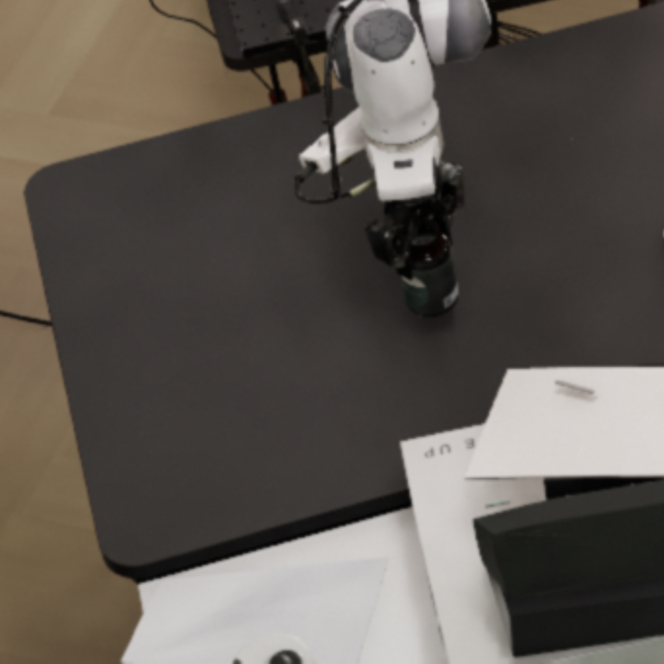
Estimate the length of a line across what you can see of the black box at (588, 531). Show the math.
Physical size ≈ 9.7 cm
Opposite edges: (582, 493), (598, 587)
Size in the image = √((598 − 582)² + (587 − 493)²) = 95 px
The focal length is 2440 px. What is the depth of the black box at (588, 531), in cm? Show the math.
Depth = focal length × physical size / size in the image = 2440 × 9.7 / 95 = 249.1 cm
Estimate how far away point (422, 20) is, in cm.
271.3
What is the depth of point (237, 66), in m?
3.289
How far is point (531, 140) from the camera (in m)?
3.153
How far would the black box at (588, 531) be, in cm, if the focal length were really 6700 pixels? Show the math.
Depth = focal length × physical size / size in the image = 6700 × 9.7 / 95 = 684.1 cm
